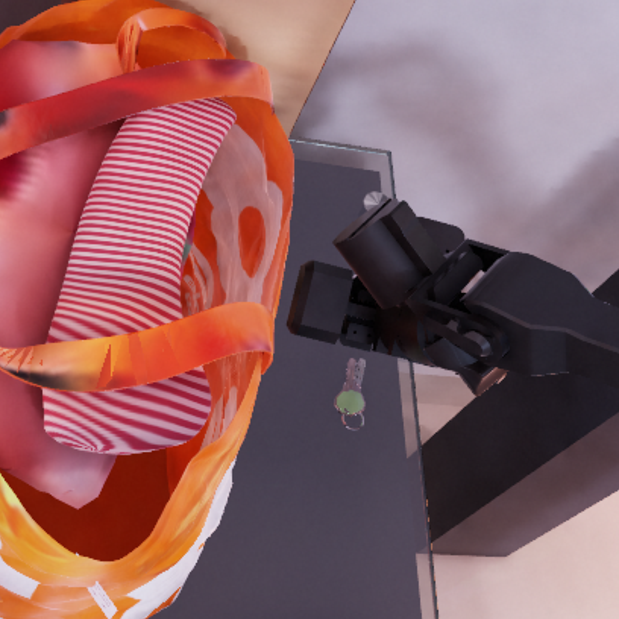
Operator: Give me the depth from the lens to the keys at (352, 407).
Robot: roughly 986 mm
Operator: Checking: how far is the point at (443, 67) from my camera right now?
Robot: roughly 1045 mm
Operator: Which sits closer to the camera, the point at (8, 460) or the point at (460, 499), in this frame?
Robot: the point at (8, 460)
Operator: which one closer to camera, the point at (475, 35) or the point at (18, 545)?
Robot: the point at (18, 545)
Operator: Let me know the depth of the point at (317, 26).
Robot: roughly 669 mm
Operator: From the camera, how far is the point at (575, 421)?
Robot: roughly 1247 mm
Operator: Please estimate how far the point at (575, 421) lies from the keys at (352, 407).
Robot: roughly 366 mm
